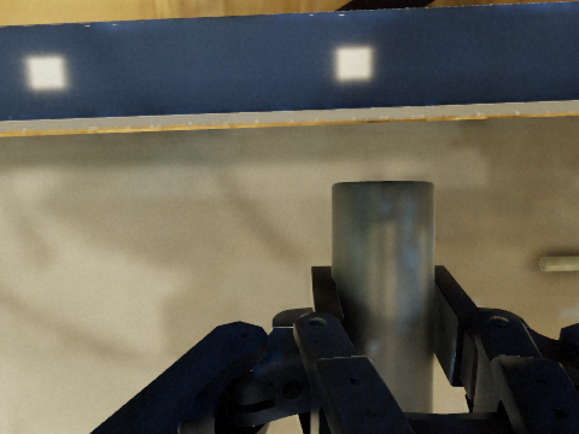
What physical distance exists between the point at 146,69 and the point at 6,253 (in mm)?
186

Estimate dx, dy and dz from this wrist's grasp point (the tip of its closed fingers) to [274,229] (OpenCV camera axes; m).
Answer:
(-0.036, -0.019, 0.070)

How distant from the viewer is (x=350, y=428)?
0.259ft

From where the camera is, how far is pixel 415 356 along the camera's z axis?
0.464 feet

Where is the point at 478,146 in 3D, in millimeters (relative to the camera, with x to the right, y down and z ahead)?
(87, -33, 231)

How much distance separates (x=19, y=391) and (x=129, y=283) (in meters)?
0.08

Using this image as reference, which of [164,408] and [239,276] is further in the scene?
[239,276]

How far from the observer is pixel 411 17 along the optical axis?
3.81 inches

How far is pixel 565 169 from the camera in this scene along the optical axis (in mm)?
233

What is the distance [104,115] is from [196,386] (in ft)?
0.19

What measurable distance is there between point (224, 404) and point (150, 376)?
0.485 feet

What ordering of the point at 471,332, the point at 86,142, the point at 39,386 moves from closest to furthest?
the point at 471,332 < the point at 86,142 < the point at 39,386

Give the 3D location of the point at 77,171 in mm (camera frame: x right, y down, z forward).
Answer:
(-102, -22, 232)

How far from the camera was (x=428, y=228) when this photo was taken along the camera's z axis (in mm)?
143

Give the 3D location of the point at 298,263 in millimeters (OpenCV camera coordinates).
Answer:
(4, 23, 240)

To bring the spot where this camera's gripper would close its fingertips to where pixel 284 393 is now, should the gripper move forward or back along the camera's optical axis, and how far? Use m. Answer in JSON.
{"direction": "back", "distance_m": 0.050}

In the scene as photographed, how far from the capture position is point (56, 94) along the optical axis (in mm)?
99

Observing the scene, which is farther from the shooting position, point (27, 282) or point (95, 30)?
point (27, 282)

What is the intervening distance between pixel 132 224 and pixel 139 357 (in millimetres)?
69

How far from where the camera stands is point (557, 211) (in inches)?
9.29

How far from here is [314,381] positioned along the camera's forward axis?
9.9 centimetres

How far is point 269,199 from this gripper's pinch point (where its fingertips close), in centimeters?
8.4

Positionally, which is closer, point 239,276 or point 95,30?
point 95,30

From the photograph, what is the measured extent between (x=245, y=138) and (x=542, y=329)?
17.3 cm

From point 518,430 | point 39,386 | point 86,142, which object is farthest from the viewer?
point 39,386

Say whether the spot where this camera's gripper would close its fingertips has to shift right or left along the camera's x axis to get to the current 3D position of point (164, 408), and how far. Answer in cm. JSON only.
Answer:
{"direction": "left", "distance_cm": 5.2}

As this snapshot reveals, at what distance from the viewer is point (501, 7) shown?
97 mm
